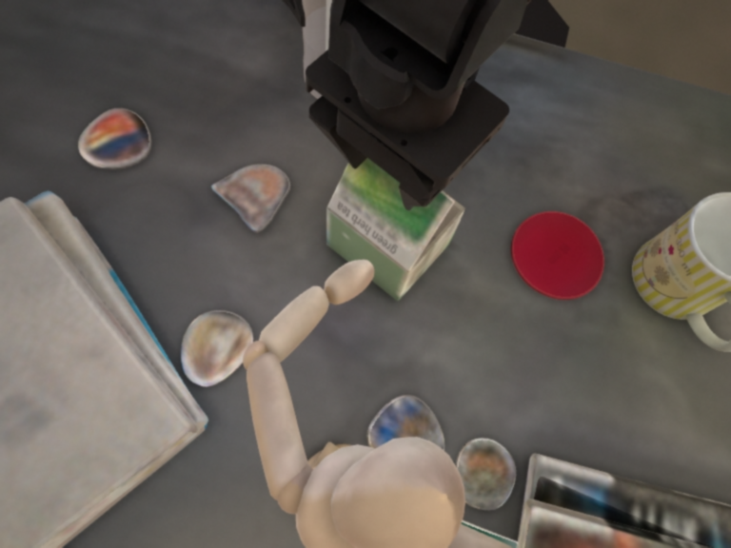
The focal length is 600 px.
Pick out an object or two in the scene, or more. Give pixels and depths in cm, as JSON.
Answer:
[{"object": "red round coaster", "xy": [549, 237], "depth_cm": 55.8}, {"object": "flat fan-shaped trinket", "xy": [247, 191], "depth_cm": 55.3}, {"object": "yellow striped mug", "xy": [692, 265], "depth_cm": 47.1}]

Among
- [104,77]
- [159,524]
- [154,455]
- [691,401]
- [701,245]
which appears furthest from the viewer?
[104,77]

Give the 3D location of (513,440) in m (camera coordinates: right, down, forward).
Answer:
(0.123, 0.137, 0.493)

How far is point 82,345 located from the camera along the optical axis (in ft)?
1.372

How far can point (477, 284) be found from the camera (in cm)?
54.0

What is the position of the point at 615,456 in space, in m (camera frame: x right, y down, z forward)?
(0.207, 0.151, 0.494)

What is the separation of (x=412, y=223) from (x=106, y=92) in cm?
35.4

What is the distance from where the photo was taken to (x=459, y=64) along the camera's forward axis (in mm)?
257

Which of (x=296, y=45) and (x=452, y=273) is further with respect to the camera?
(x=296, y=45)

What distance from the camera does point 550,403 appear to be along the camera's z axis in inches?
19.93

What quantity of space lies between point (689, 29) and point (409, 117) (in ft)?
5.682

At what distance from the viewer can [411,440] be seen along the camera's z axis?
0.181m

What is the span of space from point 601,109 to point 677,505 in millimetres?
385

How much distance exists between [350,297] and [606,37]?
1656 mm

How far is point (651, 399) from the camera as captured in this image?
1.686 ft

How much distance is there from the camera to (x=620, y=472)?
49.0cm

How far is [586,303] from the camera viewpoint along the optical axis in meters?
0.541
